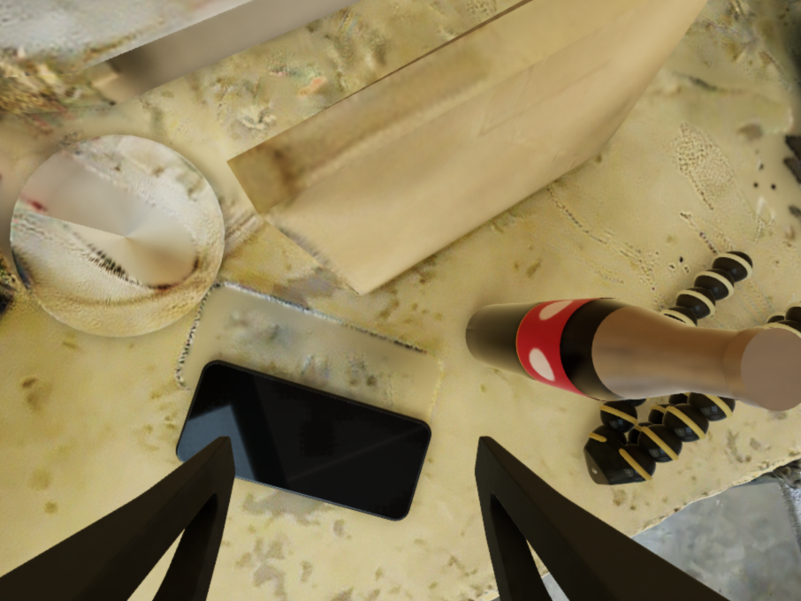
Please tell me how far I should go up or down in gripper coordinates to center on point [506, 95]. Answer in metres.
up by 0.093 m
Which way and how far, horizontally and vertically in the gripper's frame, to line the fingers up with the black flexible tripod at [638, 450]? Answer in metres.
right by 0.200 m, down by 0.138 m
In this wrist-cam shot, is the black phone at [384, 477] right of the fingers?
yes
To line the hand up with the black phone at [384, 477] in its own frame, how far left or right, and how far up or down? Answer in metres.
right by 0.018 m, down by 0.168 m
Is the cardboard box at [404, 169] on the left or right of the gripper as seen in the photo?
right
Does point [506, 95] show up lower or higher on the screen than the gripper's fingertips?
higher
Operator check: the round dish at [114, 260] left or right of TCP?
left
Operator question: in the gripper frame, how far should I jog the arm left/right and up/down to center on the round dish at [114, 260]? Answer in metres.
left by 0.179 m, down by 0.014 m
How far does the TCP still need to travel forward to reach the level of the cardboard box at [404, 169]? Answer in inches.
roughly 3.9 in
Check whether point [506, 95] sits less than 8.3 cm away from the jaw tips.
no
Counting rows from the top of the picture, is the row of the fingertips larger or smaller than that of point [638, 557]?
smaller
